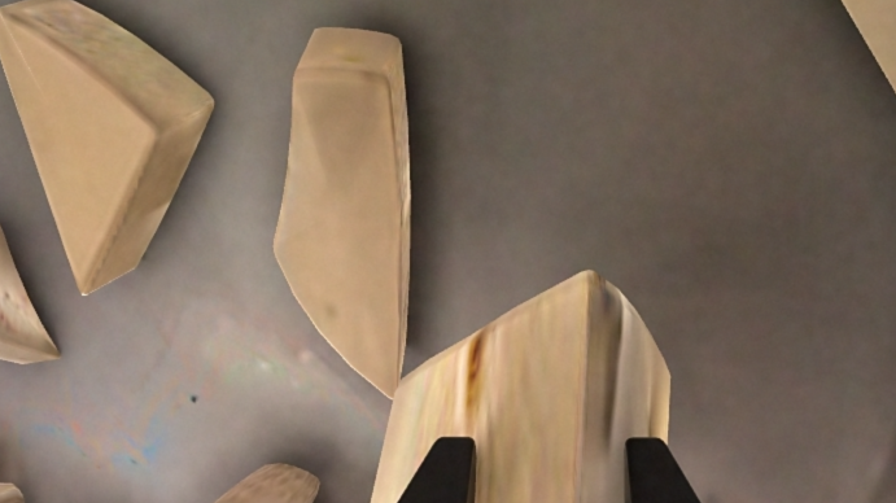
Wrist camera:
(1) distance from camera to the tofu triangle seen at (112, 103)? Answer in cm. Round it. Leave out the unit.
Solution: 19
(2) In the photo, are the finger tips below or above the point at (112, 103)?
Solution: below
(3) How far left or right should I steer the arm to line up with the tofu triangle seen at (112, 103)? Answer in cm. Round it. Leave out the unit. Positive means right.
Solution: -8
